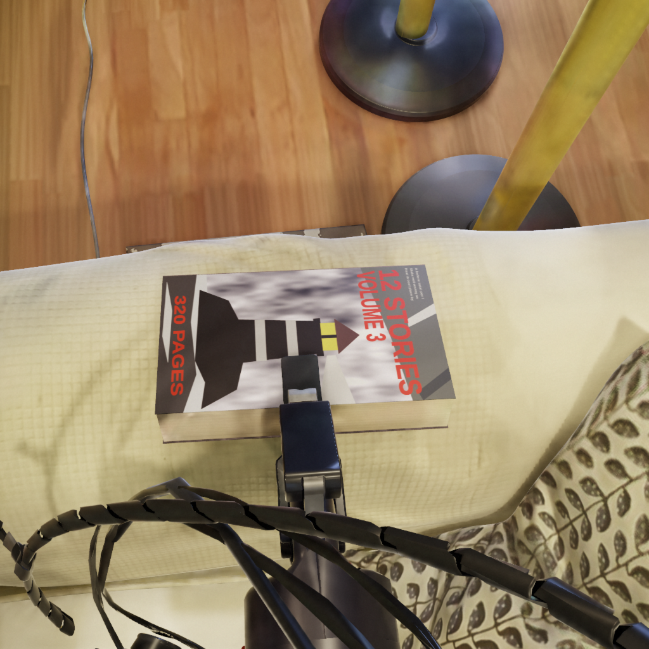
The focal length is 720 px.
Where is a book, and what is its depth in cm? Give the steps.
Location: (390, 333)
Edge pixels: (157, 360), (443, 345)
Size in pixels = sqrt((443 - 157)^2 + (360 - 345)^2) = 286 px
Actual size ≈ 17.1 cm
Depth = focal length * actual size / size in pixels = 720 * 17.1 / 286 = 43.0 cm
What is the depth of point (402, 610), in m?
0.177
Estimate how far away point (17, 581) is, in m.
0.626
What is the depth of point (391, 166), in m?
1.342
